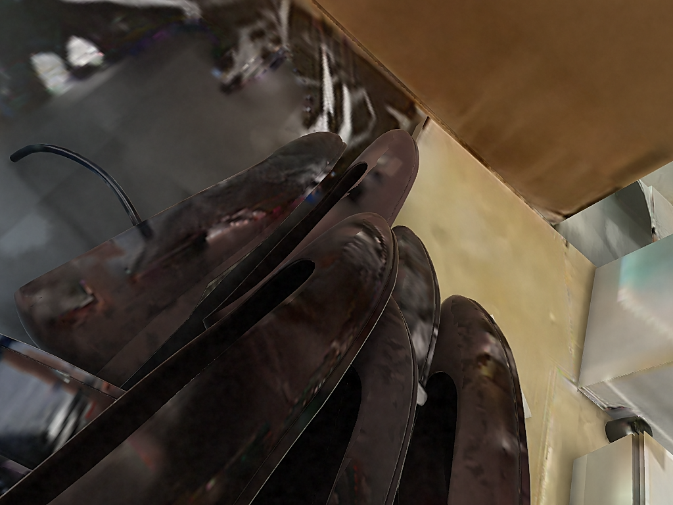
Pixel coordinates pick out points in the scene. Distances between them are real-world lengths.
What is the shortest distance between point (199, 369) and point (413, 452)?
151 mm

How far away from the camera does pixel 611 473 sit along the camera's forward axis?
0.414m

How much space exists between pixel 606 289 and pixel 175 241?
488 mm

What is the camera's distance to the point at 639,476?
1.295ft

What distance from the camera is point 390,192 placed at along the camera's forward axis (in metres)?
0.376

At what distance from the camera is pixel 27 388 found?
0.682ft

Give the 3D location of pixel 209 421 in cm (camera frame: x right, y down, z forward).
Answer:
(-4.0, 5.4, 16.7)

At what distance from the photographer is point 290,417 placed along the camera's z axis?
194 mm

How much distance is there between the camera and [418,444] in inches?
13.09

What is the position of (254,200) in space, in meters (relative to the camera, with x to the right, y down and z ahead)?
(-0.048, -0.031, 0.311)

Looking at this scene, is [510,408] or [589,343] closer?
[510,408]

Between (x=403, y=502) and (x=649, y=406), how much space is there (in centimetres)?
30.8

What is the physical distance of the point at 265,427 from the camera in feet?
0.600

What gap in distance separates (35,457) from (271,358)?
0.100 meters

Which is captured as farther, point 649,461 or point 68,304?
point 649,461

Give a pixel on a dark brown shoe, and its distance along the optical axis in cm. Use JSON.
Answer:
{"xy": [190, 256], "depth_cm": 28.0}

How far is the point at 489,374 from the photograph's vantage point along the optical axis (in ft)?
0.934

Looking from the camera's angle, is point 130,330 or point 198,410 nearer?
point 198,410
